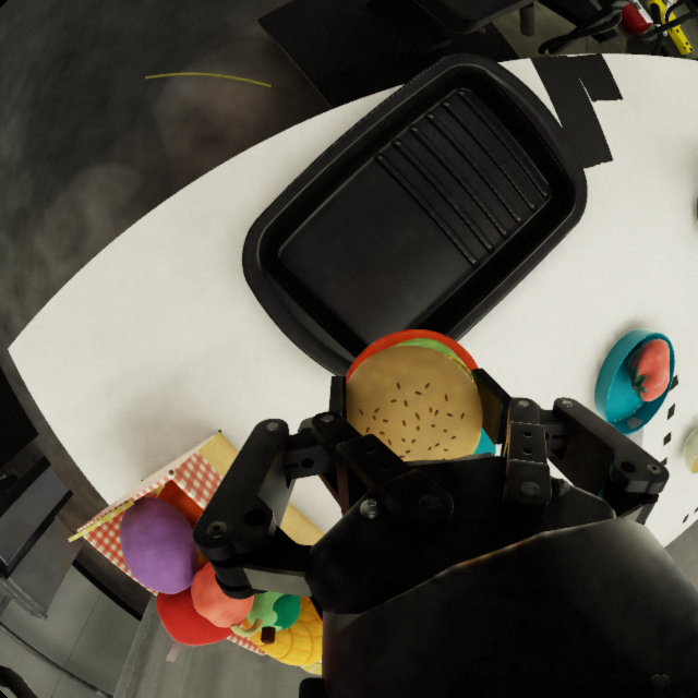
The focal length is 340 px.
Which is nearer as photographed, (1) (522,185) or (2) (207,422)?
(1) (522,185)

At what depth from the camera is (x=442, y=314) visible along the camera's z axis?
0.24m

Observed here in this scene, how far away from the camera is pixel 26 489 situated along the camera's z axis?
3.306 feet

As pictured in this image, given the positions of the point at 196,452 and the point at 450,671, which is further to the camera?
the point at 196,452

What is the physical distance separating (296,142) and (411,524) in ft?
0.78

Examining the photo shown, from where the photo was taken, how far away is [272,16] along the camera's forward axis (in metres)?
0.60

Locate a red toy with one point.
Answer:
(645,375)

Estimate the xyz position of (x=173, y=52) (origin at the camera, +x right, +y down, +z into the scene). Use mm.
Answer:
(-580, -981, 695)

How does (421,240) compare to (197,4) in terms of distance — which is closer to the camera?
(421,240)

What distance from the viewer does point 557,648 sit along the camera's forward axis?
2.1 centimetres

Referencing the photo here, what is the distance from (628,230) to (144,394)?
476mm

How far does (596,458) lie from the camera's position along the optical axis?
0.296 ft

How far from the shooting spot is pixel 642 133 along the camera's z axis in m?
0.19

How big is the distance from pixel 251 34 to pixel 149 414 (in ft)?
3.74

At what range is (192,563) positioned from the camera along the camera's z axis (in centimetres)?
19.5

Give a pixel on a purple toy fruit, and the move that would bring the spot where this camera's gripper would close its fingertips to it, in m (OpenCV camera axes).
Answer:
(152, 538), offset (-0.168, 0.113, 0.011)

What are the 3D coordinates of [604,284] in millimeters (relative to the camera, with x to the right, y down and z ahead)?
(233, -59, 241)

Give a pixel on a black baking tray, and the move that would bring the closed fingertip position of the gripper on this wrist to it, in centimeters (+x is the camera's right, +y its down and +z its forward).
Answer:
(362, 228), offset (-2.1, -10.4, 5.6)

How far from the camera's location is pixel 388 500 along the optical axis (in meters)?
0.07

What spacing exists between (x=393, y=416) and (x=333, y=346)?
0.340 feet
